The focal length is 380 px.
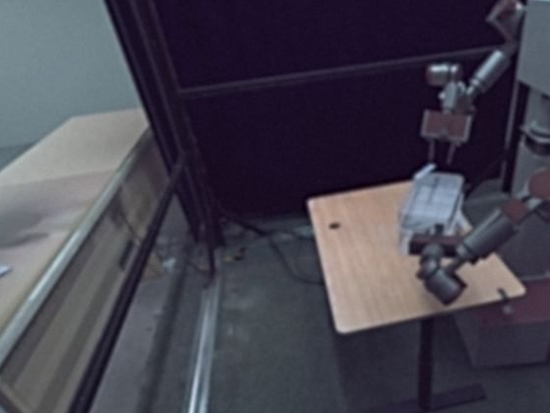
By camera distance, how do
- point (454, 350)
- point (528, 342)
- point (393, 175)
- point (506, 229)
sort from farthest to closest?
point (393, 175) → point (454, 350) → point (528, 342) → point (506, 229)

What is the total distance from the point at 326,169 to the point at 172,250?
1.185m

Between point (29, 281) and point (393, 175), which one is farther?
point (393, 175)

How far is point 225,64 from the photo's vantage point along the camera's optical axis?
7.820 ft

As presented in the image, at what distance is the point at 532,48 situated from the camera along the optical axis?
1.111 metres

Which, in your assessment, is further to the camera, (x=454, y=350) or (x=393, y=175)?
(x=393, y=175)

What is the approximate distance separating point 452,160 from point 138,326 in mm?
2303

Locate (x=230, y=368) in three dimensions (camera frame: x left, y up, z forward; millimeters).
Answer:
(166, -745, 1798)

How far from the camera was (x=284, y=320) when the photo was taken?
196.5 cm

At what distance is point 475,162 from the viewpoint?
8.616 feet

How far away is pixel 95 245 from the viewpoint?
1.788 meters

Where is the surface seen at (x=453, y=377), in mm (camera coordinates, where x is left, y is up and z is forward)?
(-777, -724, 1484)

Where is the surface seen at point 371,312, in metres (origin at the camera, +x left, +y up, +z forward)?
(-0.312, -0.327, 1.118)

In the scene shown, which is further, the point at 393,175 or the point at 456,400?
the point at 393,175

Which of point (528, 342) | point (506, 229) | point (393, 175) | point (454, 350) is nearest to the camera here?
point (506, 229)

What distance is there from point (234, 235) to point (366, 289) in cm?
162.9

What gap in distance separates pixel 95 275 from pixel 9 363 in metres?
0.541

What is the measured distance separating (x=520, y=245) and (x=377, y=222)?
58.2 cm

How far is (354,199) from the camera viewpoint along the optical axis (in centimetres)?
169.2

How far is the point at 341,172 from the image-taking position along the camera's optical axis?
267.3 cm

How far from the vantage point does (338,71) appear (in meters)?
2.036

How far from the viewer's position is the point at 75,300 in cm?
157.9

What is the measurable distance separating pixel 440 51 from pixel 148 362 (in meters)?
2.401
